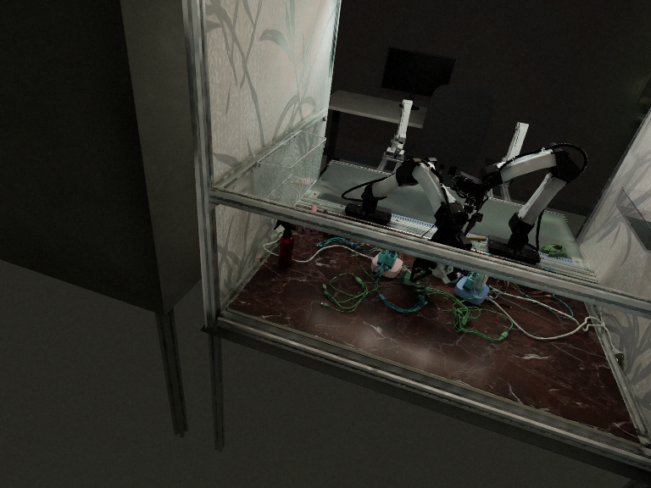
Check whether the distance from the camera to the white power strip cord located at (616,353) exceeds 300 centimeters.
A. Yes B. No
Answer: B
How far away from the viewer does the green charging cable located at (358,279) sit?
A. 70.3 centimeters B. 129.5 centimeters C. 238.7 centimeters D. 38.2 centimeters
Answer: B
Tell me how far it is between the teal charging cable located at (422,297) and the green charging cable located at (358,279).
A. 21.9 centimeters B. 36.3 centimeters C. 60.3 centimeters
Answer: A
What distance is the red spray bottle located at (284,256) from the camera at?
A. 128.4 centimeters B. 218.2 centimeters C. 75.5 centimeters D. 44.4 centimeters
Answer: A
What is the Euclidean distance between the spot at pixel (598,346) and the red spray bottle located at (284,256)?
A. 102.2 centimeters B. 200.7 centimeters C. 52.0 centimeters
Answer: A
